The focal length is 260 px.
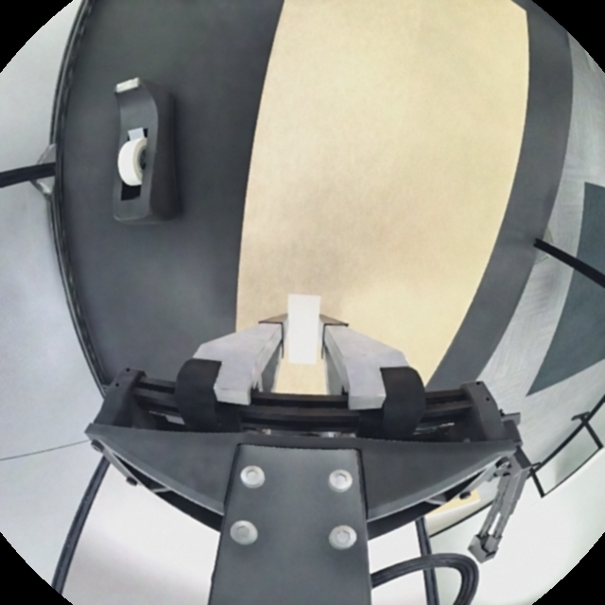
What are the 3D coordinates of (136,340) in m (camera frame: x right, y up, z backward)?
(-0.276, -0.064, -0.372)

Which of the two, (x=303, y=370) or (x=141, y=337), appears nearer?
(x=303, y=370)

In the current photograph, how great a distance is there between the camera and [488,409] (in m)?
0.073

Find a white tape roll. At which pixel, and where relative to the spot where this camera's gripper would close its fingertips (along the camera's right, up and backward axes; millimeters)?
(137,150), offset (-161, 158, -23)

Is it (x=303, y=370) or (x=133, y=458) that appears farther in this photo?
(x=303, y=370)

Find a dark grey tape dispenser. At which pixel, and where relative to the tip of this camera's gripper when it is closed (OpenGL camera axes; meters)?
(157, 176), offset (-0.148, 0.138, -0.049)

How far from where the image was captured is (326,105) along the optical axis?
0.408 feet

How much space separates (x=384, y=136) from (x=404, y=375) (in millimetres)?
137

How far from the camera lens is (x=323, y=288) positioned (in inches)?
7.21

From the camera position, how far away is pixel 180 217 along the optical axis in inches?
10.99

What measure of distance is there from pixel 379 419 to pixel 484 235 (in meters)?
0.164

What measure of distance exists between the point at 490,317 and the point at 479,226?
25.6 cm

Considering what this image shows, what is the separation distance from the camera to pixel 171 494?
3.10 inches

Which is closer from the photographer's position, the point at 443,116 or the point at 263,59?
the point at 443,116

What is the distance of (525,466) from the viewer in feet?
1.098

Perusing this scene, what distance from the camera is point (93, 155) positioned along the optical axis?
0.231 metres

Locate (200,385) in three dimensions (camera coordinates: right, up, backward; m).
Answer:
(-0.033, -0.027, -0.078)

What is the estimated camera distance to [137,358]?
1.285 feet

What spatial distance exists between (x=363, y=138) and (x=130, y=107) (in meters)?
0.240
